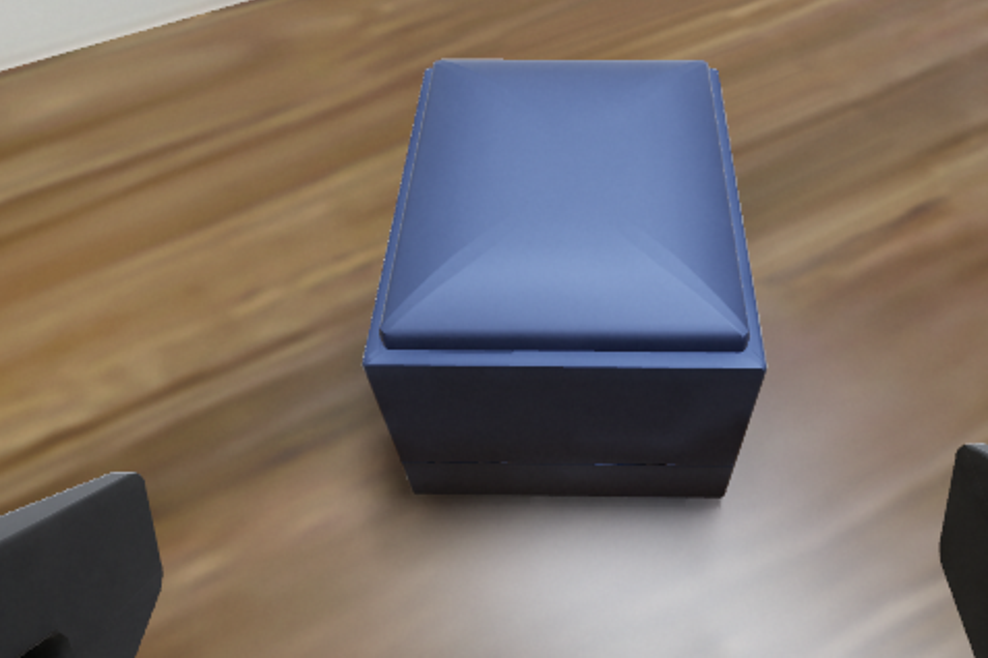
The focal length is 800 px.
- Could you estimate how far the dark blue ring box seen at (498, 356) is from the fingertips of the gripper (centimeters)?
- About 3.4 centimeters straight-line.
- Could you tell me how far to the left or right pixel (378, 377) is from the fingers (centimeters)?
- 2.5 centimeters to the left.
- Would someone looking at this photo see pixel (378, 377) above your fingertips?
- Yes.
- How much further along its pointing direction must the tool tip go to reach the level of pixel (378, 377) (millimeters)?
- 34 millimeters more.
